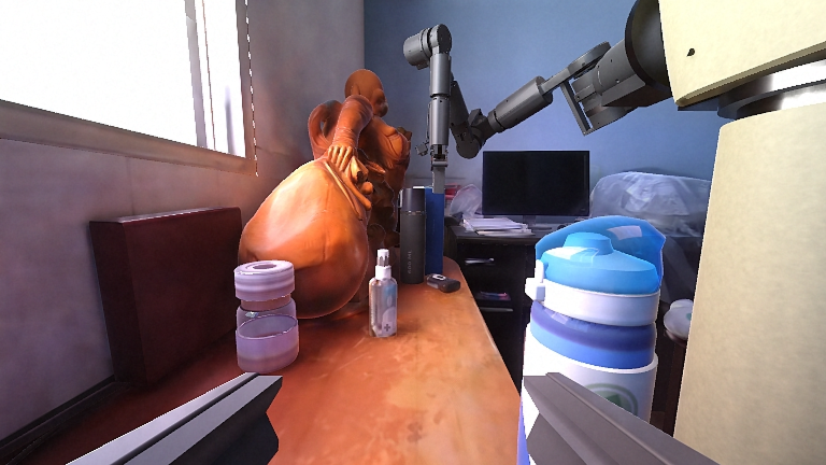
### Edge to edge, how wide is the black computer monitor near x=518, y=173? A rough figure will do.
about 49 centimeters

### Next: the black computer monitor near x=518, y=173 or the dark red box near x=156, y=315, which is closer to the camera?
the dark red box

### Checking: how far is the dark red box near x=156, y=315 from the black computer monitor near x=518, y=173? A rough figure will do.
about 135 centimeters

